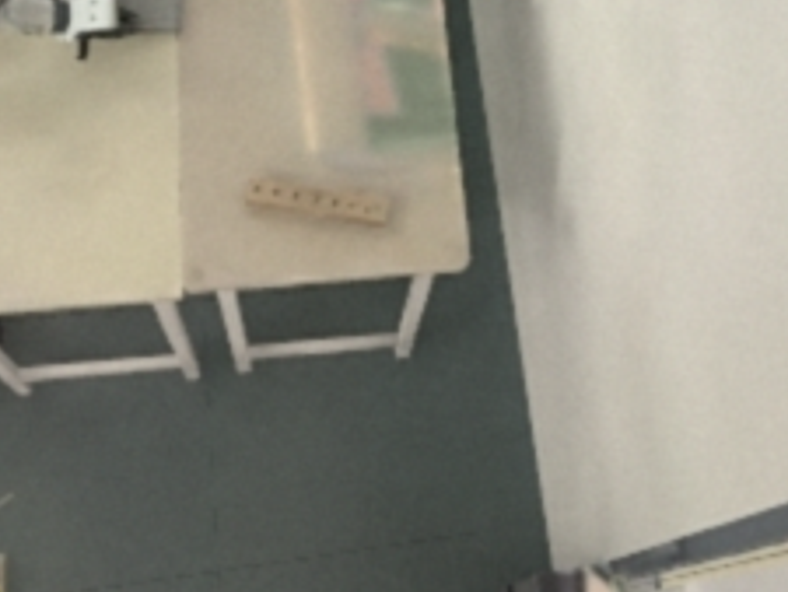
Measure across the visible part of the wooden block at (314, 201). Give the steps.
True size ≈ 19.2 cm
Opposite edges: (245, 191), (385, 213)
Apparent size = √((385 − 245)² + (213 − 191)²) = 142 px
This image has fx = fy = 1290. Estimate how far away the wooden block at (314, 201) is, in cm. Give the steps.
Distance from the camera = focal length × true size ÷ apparent size = 1290 × 19.2 ÷ 142 = 174.4 cm
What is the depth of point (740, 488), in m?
1.347
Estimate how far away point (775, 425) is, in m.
1.234
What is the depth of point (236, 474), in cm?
238.5
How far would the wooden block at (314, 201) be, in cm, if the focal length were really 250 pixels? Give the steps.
Distance from the camera = focal length × true size ÷ apparent size = 250 × 19.2 ÷ 142 = 33.8 cm
